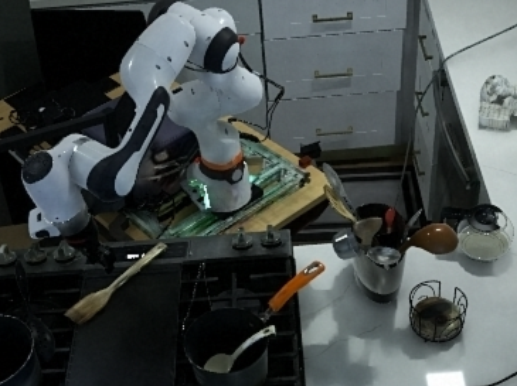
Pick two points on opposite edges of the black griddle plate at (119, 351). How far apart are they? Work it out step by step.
True span ≈ 23.5 cm
Opposite edges: (71, 352), (175, 359)
Span in pixels = √((175 − 71)² + (359 − 352)²) = 104 px
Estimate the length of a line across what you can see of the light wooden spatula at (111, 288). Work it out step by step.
True span ≈ 29.3 cm
Opposite edges: (72, 319), (167, 245)
Span in pixels = √((167 − 72)² + (319 − 245)²) = 120 px
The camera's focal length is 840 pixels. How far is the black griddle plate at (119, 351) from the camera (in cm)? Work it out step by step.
Depth = focal length × true span / span in pixels = 840 × 23.5 / 104 = 189.8 cm
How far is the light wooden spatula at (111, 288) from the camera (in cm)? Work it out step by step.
Depth = focal length × true span / span in pixels = 840 × 29.3 / 120 = 205.1 cm
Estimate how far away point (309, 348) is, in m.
1.83
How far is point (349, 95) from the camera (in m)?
3.36
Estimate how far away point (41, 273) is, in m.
2.02
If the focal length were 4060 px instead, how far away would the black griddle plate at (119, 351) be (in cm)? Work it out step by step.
Depth = focal length × true span / span in pixels = 4060 × 23.5 / 104 = 917.4 cm
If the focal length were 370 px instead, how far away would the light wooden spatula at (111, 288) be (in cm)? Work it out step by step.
Depth = focal length × true span / span in pixels = 370 × 29.3 / 120 = 90.3 cm
